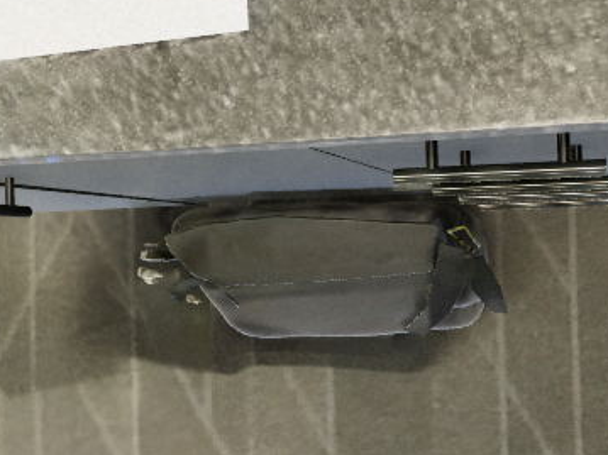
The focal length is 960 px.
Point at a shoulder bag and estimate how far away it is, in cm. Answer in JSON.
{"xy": [270, 271], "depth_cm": 130.3}
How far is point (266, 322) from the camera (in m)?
1.45
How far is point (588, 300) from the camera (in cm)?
140.6
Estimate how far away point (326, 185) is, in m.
1.18
